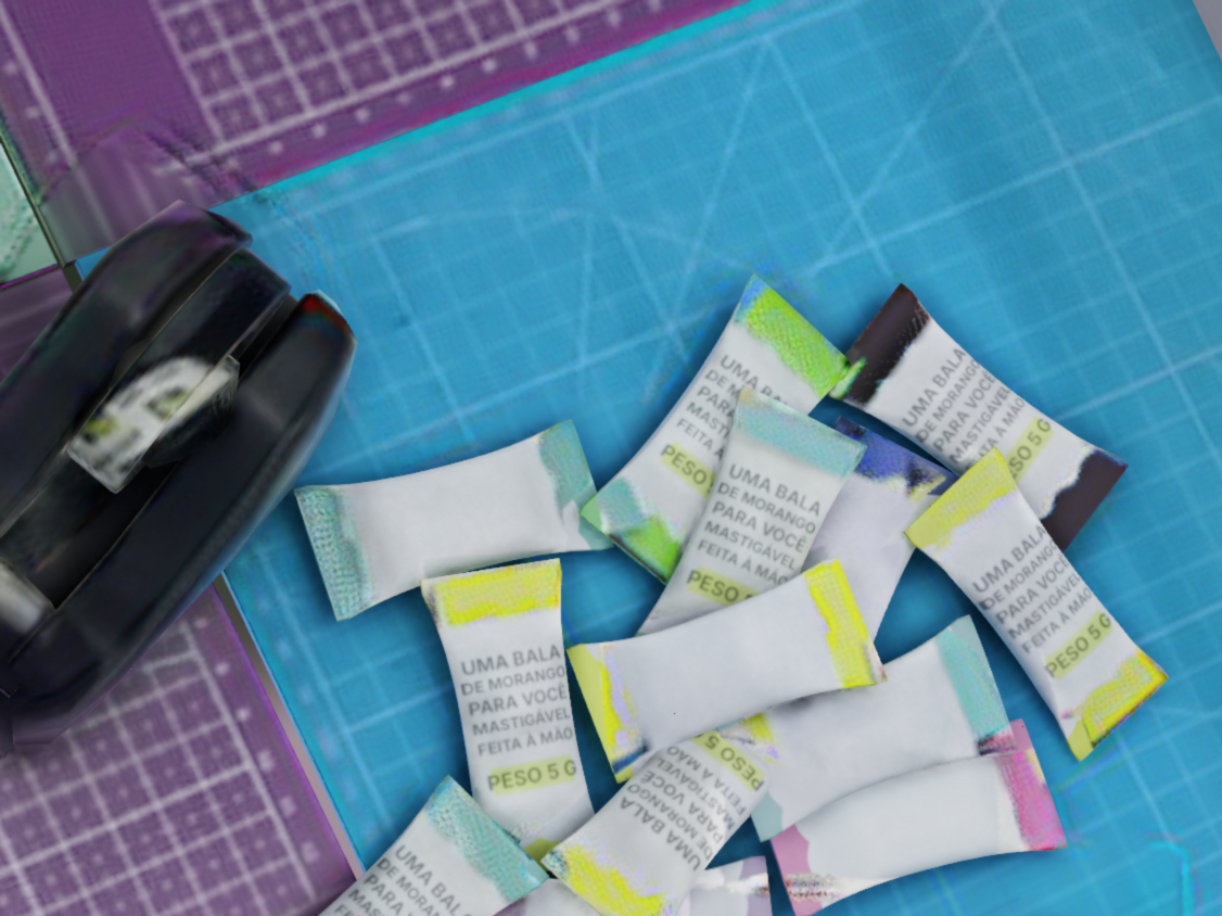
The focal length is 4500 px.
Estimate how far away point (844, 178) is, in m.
0.943
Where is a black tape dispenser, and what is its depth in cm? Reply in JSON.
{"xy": [92, 499], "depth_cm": 86.5}
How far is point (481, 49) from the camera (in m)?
0.927
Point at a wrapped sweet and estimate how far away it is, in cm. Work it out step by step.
Pixel: (692, 689)
Opposite edges: (591, 716), (860, 614)
Span in pixels = √((860 - 591)² + (716 - 614)²) = 288 px
Actual span ≈ 5.8 cm
Depth = focal length · actual span / span in pixels = 4500 · 5.8 / 288 = 90.6 cm
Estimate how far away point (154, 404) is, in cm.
83.1
